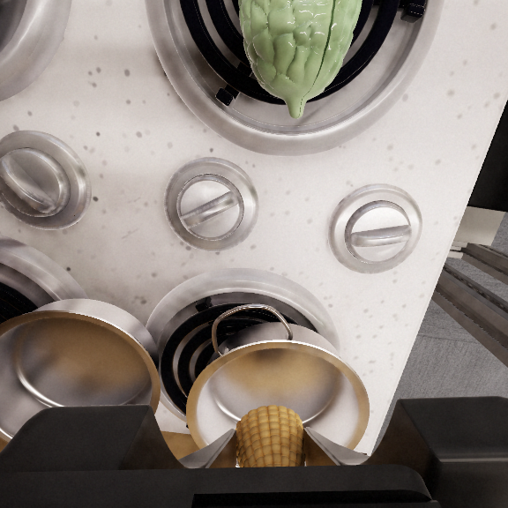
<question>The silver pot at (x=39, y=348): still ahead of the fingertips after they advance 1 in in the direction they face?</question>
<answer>Yes</answer>
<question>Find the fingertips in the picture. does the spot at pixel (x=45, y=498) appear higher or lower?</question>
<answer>Lower</answer>
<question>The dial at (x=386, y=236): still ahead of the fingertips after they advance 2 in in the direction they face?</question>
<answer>No</answer>
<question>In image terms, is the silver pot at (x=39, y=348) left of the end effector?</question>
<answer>Yes</answer>
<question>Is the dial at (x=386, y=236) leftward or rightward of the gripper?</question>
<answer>right</answer>
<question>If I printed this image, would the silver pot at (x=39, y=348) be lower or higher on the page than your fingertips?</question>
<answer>Higher</answer>
